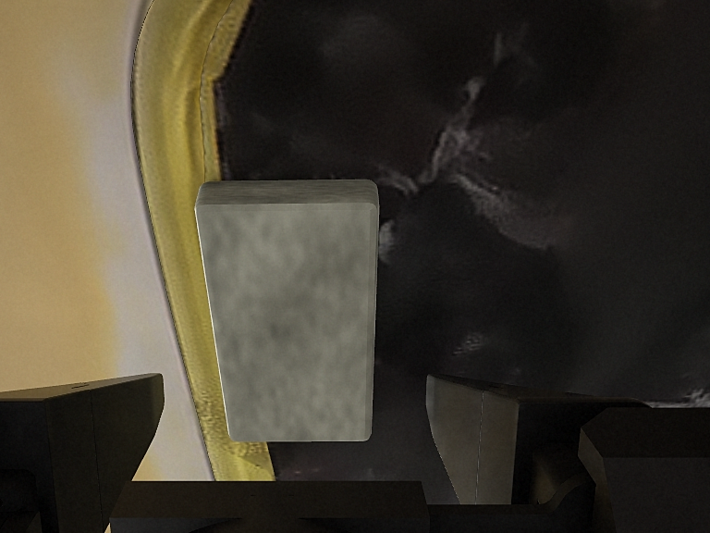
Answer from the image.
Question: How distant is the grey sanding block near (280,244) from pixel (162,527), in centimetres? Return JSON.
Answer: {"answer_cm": 11.1}

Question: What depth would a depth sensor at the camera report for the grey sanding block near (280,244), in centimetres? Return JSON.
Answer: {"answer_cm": 20.9}

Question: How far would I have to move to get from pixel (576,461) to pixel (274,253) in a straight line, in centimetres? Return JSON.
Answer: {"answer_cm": 10.4}

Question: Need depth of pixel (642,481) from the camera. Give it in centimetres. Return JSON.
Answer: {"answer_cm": 12.2}

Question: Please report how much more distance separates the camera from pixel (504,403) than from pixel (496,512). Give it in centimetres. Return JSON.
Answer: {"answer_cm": 2.2}

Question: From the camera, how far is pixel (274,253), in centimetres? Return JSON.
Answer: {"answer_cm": 21.1}

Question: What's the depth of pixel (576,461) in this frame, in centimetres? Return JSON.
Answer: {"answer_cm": 14.1}

